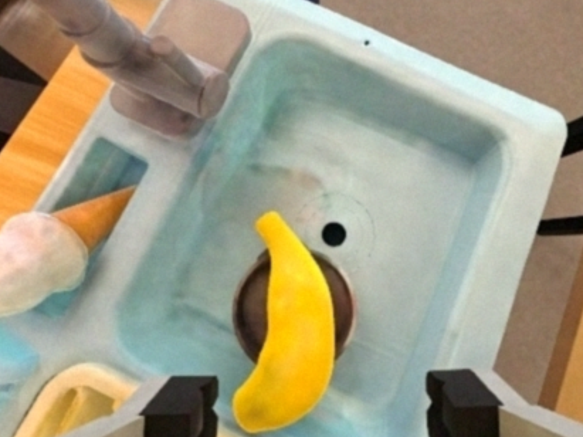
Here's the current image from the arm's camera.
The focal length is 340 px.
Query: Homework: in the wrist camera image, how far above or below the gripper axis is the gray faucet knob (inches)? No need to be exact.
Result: up: 4
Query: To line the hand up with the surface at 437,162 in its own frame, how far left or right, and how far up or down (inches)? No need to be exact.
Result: right: 4, up: 3
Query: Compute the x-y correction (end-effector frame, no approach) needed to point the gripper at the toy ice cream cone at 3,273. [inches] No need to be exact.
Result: left: 5, up: 1
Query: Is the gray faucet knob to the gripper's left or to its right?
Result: left
